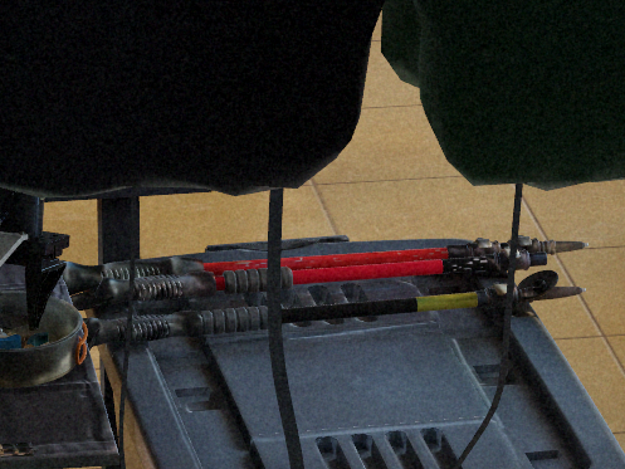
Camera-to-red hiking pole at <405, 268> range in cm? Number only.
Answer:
449
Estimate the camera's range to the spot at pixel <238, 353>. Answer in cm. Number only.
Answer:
435
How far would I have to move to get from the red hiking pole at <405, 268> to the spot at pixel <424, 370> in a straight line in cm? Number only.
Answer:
21
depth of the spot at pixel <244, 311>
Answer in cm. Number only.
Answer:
435
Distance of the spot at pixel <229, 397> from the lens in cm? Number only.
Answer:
425
